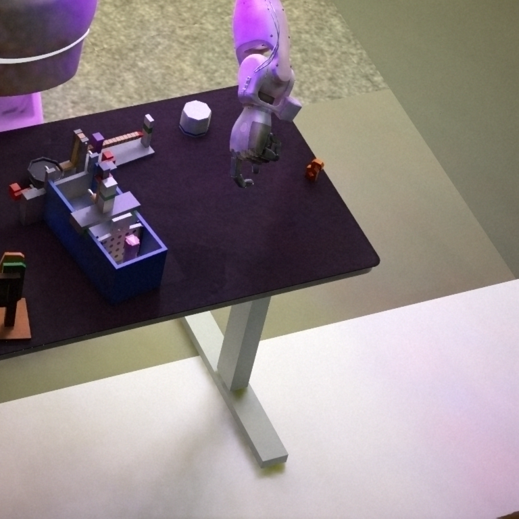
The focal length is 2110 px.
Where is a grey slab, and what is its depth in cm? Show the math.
Pixel: (88, 217)
Opposite edges: (73, 226), (116, 190)
Span in pixels = sqrt((116 - 73)**2 + (226 - 190)**2) = 56 px
Real span ~ 11.9 cm
Distance from the camera = focal length * real span / span in pixels = 2110 * 11.9 / 56 = 448.4 cm
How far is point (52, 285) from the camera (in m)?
4.396
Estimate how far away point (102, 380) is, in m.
5.208
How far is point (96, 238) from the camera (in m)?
4.344
